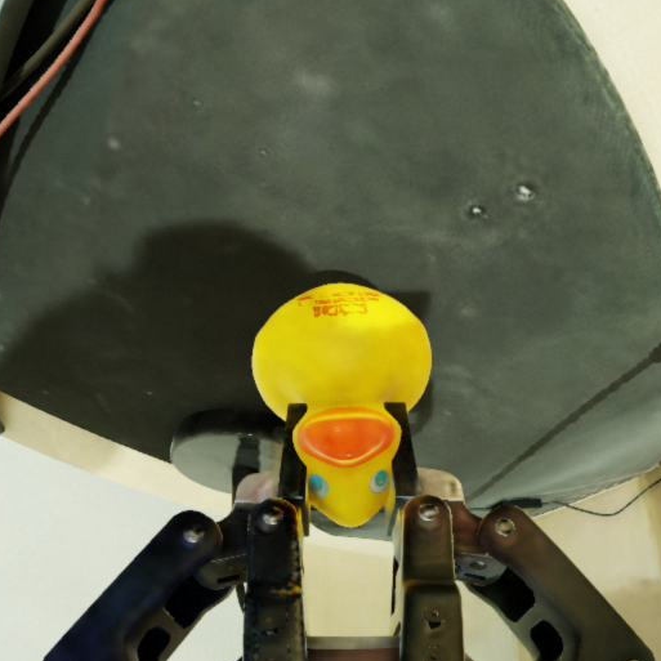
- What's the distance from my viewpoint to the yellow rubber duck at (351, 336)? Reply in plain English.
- It's about 11.8 cm away.
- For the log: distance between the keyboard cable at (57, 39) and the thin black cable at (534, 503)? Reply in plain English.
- approx 48.8 cm
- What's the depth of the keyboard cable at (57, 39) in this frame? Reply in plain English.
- Somewhere near 10.0 cm.
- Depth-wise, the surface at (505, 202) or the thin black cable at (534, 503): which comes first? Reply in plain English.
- The closer one is the surface at (505, 202).
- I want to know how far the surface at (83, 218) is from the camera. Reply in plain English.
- The camera is 16.3 cm from the surface at (83, 218).
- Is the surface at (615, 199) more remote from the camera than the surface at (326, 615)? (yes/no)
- No
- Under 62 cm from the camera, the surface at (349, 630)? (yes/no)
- Yes
